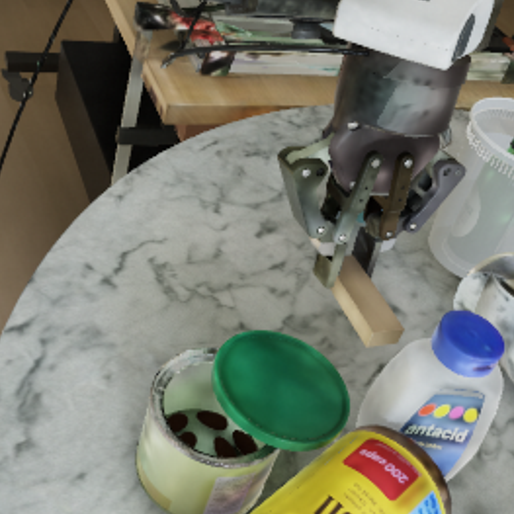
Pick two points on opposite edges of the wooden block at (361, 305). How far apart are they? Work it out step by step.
True size ≈ 2.9 cm
Edges: (345, 316), (380, 293)
Size in the image = √((380 - 345)² + (316 - 293)²) = 42 px
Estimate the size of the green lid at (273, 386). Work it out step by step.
True size ≈ 8.7 cm
Edges: (215, 357), (345, 422)
Size in the image = √((345 - 215)² + (422 - 357)²) = 145 px
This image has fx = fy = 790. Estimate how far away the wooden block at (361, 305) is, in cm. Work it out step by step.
Distance from the camera = focal length × true size / size in the image = 790 × 2.9 / 42 = 54.5 cm
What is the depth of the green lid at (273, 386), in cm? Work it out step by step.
Distance from the camera = focal length × true size / size in the image = 790 × 8.7 / 145 = 47.4 cm
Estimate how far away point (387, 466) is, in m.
0.434
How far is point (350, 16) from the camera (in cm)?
39.9
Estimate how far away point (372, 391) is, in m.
0.497
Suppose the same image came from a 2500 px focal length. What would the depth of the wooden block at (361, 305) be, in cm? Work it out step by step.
Distance from the camera = focal length × true size / size in the image = 2500 × 2.9 / 42 = 172.6 cm
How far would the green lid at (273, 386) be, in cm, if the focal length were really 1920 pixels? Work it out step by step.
Distance from the camera = focal length × true size / size in the image = 1920 × 8.7 / 145 = 115.2 cm
